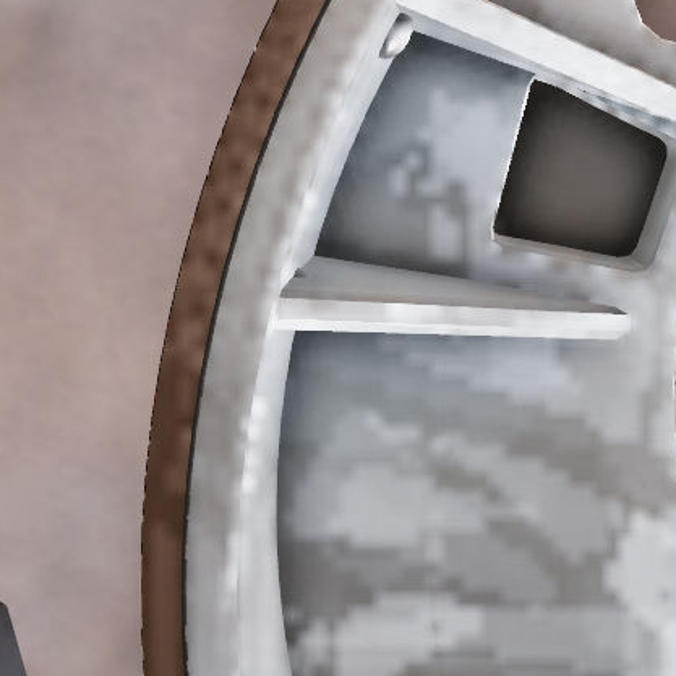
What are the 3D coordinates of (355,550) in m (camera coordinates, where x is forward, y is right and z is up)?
(0.112, 0.002, -0.022)

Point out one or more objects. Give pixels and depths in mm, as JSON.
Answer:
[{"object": "brake shoe", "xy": [406, 380], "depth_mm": 108}]

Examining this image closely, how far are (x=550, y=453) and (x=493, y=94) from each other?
0.037 m

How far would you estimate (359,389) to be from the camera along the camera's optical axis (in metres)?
0.108

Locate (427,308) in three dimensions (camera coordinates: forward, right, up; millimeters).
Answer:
(90, 8, 3)

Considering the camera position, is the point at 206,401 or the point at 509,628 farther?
the point at 509,628

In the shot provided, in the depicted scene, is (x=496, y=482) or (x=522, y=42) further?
(x=496, y=482)

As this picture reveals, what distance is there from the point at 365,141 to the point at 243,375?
32 mm

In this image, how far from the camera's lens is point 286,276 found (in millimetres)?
84

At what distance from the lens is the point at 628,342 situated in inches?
4.12

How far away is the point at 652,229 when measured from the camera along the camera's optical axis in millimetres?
107

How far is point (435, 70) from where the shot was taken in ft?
0.334

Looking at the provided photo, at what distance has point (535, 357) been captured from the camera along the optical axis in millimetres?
106

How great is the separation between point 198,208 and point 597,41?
0.045m

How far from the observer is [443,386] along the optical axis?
107 millimetres

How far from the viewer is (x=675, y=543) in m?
0.108

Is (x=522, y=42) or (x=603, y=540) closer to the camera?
(x=522, y=42)
